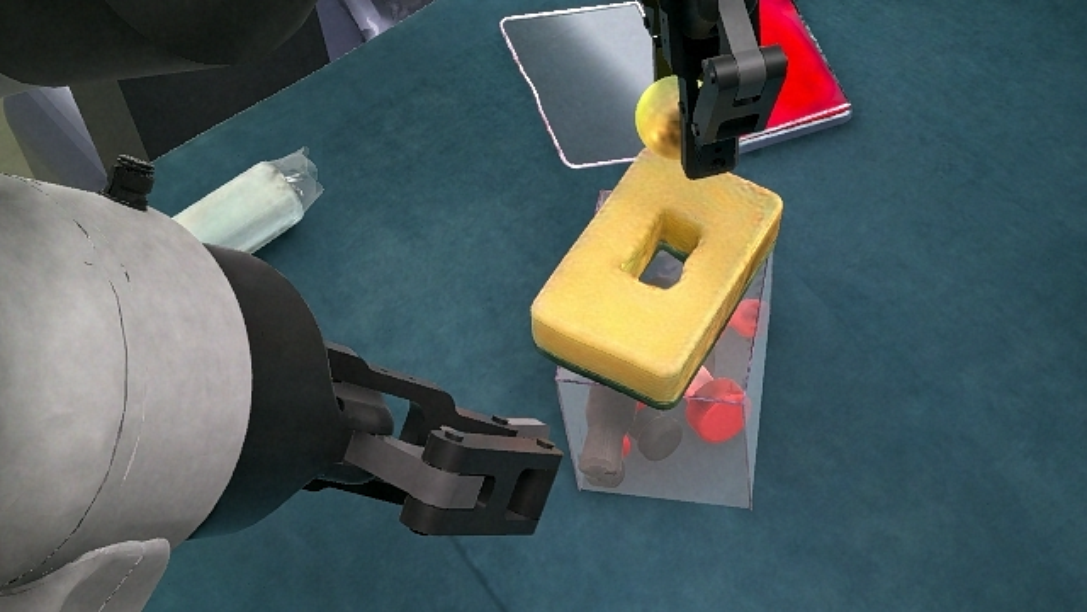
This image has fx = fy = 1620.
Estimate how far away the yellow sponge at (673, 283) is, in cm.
68.6
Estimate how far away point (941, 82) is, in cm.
89.0
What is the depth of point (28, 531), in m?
0.31
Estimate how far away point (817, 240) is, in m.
0.83
